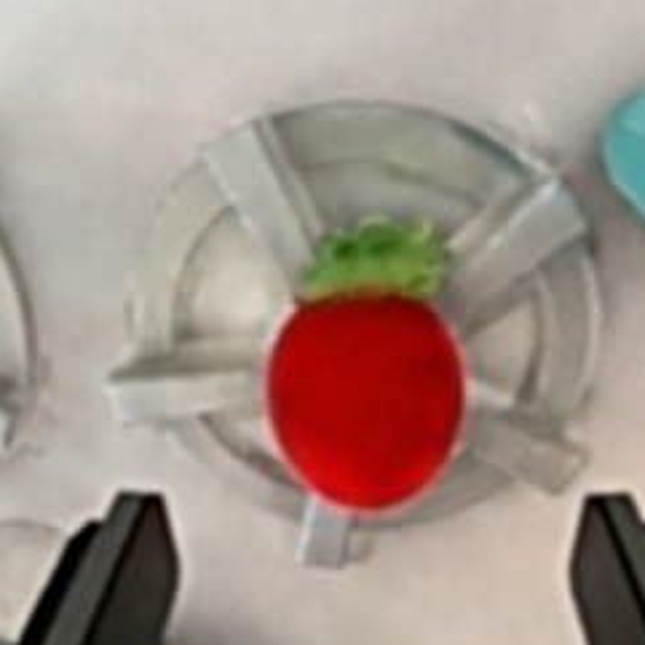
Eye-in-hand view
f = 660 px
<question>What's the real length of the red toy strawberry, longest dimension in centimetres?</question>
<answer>6.8 cm</answer>
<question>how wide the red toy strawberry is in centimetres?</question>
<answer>4.3 cm</answer>
